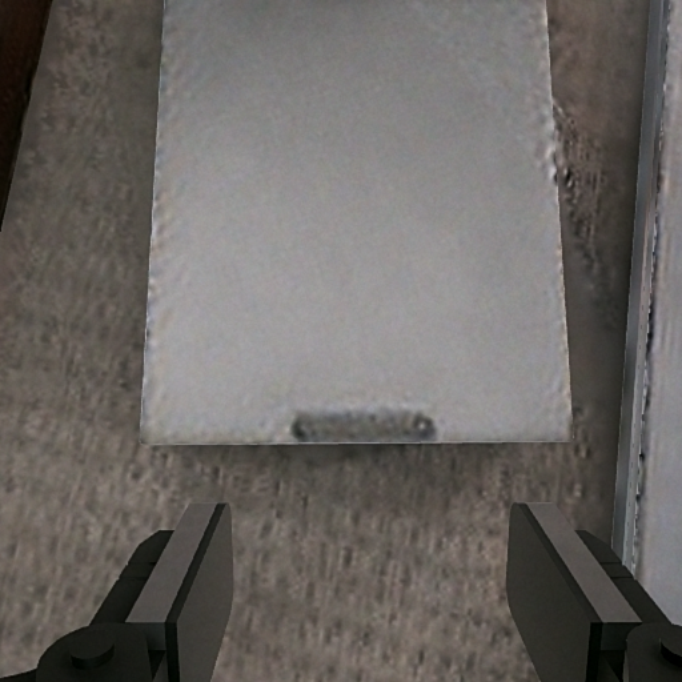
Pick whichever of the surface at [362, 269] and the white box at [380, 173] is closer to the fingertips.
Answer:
The surface at [362, 269].
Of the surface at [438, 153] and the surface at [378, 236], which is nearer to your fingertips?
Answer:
The surface at [378, 236].
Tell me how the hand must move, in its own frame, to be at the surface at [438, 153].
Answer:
0.7 inches right, 2.9 inches up and 1.9 inches forward.
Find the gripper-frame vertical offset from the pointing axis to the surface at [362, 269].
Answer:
1.9 inches up.
